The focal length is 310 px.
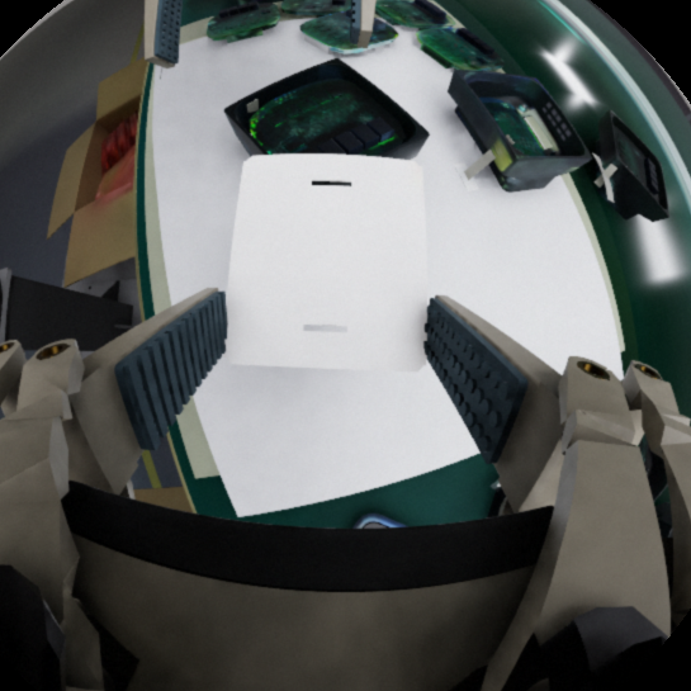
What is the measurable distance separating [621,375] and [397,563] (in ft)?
1.03

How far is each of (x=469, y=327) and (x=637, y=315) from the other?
30.2cm

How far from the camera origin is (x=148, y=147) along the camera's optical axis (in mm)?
187

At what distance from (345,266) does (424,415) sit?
0.419 feet

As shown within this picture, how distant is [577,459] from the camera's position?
0.02 m

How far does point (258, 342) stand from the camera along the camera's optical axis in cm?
9.4

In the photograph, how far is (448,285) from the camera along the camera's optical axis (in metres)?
0.19

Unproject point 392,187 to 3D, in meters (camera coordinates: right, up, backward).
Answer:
(0.017, 0.056, -0.098)

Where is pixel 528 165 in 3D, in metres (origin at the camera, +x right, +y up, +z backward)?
(0.125, 0.122, -0.157)

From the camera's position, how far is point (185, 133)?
18.7 centimetres

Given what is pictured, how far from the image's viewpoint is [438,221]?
195 mm

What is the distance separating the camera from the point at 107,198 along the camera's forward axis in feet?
1.71

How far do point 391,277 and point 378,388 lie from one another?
104 mm

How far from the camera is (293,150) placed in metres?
0.15

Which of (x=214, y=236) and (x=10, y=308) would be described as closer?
(x=214, y=236)

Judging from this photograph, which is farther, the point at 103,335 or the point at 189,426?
the point at 103,335

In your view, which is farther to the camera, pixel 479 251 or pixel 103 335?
pixel 103 335
